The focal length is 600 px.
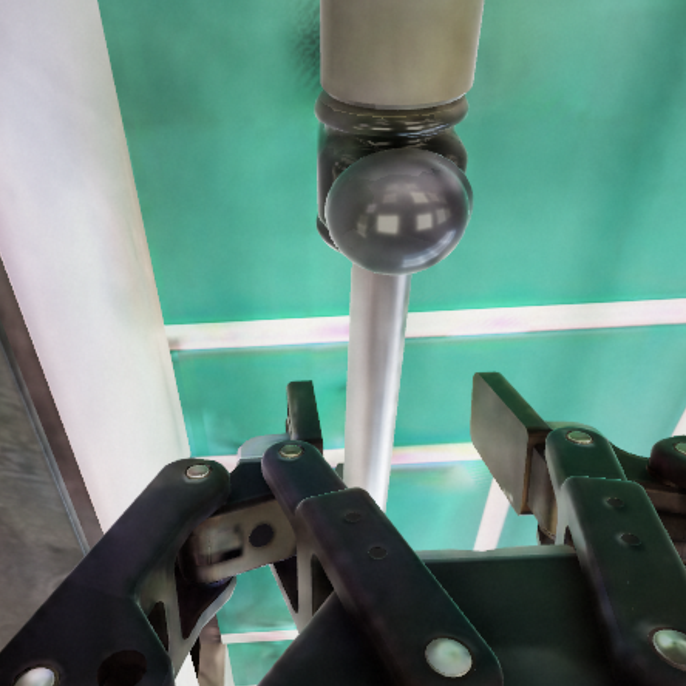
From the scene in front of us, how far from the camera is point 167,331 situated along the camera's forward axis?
0.254m

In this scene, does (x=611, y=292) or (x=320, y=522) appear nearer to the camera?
(x=320, y=522)

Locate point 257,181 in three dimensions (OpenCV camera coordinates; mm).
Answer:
(-32, -60, 216)

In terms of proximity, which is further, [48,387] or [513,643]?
[48,387]

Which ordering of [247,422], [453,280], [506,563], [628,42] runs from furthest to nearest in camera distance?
[247,422]
[453,280]
[628,42]
[506,563]

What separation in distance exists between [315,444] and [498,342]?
17.1cm

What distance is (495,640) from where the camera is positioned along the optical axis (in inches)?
3.16

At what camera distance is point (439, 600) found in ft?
0.255

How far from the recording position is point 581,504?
0.319 ft

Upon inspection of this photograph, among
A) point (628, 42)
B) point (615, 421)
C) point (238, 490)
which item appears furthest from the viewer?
point (615, 421)

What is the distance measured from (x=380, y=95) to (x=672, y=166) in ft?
0.554

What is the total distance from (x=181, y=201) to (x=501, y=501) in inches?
9.97

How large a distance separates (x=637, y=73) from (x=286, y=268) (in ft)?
0.463

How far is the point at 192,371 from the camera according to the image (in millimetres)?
270

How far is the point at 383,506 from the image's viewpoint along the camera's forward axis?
214 millimetres

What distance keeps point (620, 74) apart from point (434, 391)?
0.153 metres

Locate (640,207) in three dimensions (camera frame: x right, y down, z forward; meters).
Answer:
(0.116, -0.054, 0.244)

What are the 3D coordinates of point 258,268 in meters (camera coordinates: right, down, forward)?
(-0.035, -0.031, 0.239)

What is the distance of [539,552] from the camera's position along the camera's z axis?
0.323 ft

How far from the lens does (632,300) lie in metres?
0.274

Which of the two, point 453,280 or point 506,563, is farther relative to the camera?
point 453,280

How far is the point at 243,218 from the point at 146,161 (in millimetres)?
41

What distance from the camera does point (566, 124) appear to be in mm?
218
